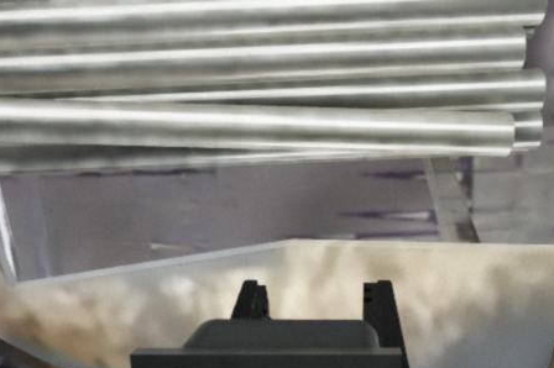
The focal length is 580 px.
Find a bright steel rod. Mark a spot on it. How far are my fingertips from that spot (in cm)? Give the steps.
Where the fingertips would meet: pixel (318, 305), depth ≈ 15.2 cm
Bright steel rod: pixel (194, 127), depth ≈ 18.1 cm
Ahead = object depth - fingertip depth = 18.1 - 15.2 = 2.9 cm
Right of the fingertips ≈ -4.0 cm
Down from the fingertips ≈ -5.3 cm
Distance = sqrt(ahead^2 + right^2 + down^2) = sqrt(2.9^2 + (-4.0)^2 + (-5.3)^2) = 7.2 cm
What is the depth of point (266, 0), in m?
0.175
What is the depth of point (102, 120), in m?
0.180
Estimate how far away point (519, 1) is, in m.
0.173
